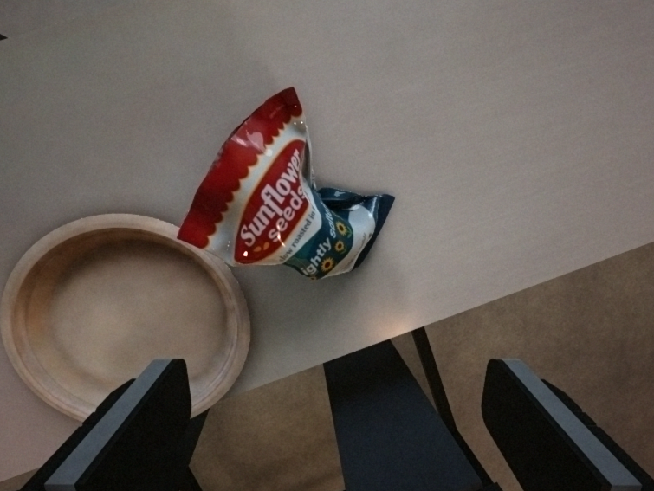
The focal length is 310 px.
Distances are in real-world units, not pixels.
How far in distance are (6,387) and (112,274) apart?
16.3 centimetres

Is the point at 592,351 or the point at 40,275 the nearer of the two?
the point at 40,275

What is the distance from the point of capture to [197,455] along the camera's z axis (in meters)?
1.178

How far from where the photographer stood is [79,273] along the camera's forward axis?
306 mm

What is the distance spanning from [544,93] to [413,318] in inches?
10.80

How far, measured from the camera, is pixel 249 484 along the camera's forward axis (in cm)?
122.7

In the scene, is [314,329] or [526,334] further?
[526,334]

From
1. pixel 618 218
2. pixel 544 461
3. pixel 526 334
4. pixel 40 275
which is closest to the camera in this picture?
pixel 544 461

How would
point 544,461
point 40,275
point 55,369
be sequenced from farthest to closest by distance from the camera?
1. point 55,369
2. point 40,275
3. point 544,461

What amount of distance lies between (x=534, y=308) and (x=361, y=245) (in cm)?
124.8

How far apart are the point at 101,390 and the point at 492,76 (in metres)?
0.514

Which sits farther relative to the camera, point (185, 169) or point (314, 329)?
point (314, 329)

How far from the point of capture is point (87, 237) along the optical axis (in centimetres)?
28.7

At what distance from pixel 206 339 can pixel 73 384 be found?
0.443 ft

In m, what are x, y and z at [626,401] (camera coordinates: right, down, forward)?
(1.310, 0.683, 1.362)

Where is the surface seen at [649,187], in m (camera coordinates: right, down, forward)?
(0.370, -0.066, 0.359)

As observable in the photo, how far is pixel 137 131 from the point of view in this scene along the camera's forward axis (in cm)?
29.0

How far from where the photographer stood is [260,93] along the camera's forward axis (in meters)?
0.296

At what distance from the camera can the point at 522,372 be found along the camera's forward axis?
0.257 ft

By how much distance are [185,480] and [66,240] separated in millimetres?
1124

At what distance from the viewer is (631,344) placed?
1309mm

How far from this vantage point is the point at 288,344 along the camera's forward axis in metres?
0.345

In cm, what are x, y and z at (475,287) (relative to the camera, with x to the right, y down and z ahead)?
(17.0, 4.9, 35.8)
